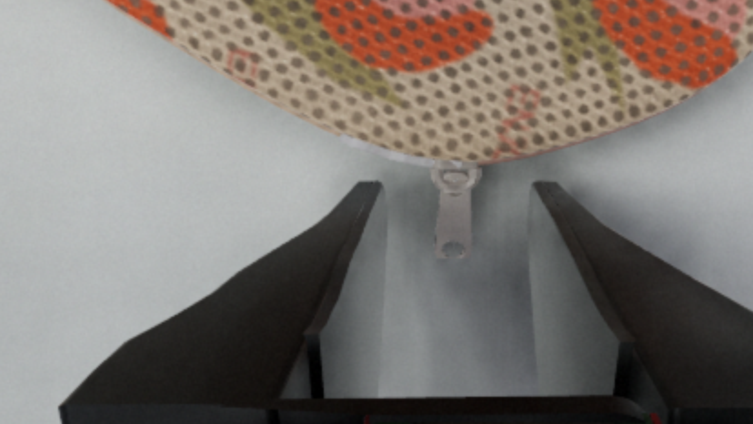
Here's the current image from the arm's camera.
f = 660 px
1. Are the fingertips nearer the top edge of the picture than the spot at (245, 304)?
Yes.
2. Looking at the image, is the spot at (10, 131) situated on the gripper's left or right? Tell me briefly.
The spot at (10, 131)? left.
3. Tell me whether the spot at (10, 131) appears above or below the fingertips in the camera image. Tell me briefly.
In the camera image, the spot at (10, 131) is above the fingertips.
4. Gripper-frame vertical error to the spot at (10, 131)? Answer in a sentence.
It's 0.8 inches up.
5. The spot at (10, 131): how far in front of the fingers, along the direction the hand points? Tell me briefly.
Roughly 0.6 inches.
